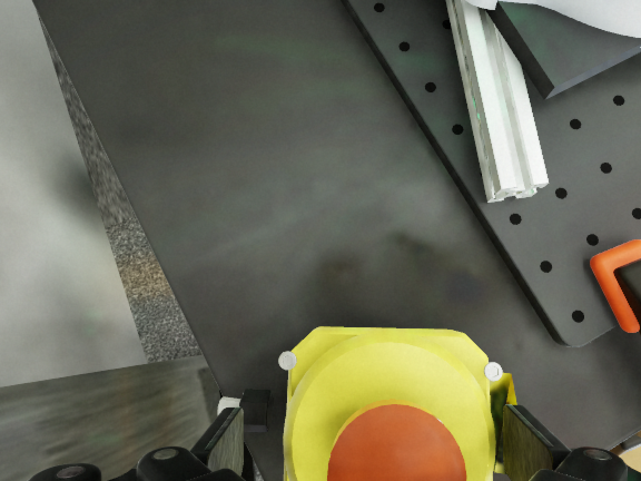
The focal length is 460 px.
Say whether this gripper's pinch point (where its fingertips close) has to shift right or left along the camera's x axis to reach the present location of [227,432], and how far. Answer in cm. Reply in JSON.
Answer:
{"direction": "left", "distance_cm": 4.5}

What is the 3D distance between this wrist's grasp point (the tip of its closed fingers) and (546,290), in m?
0.099

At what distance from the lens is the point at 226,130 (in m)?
0.234

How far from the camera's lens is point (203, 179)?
0.755ft

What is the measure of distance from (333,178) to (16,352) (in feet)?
2.064

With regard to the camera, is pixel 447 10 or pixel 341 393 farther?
pixel 447 10

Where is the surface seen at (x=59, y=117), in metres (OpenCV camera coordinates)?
(-0.588, -0.279, 1.081)

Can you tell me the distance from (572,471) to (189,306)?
170 millimetres

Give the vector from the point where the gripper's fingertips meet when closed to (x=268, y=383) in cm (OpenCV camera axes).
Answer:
(-4.1, 0.1, 4.7)

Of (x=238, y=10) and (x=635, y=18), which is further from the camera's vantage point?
(x=238, y=10)

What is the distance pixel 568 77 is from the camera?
18.1 centimetres

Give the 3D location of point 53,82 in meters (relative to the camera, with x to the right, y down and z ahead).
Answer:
(-0.625, -0.372, 1.128)

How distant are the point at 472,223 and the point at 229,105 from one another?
135mm

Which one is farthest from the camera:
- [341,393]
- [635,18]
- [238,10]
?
[238,10]

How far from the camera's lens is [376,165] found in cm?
22.5

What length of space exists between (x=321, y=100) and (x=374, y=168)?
0.045 meters

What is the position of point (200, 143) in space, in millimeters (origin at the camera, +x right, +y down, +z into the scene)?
(-59, -49, 234)

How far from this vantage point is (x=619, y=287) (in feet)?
0.610

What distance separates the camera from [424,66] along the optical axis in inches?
8.74

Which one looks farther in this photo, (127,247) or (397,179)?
(127,247)

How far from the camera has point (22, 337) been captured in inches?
26.77

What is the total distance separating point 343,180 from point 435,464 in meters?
0.143

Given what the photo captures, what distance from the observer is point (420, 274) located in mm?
213

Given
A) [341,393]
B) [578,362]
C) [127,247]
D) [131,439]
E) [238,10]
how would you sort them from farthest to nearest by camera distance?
[127,247] > [131,439] > [238,10] > [578,362] > [341,393]

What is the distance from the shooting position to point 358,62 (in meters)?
0.236

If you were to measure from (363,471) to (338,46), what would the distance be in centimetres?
20.3

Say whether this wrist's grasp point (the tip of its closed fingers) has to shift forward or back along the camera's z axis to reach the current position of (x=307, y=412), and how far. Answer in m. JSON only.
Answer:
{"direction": "back", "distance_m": 0.021}
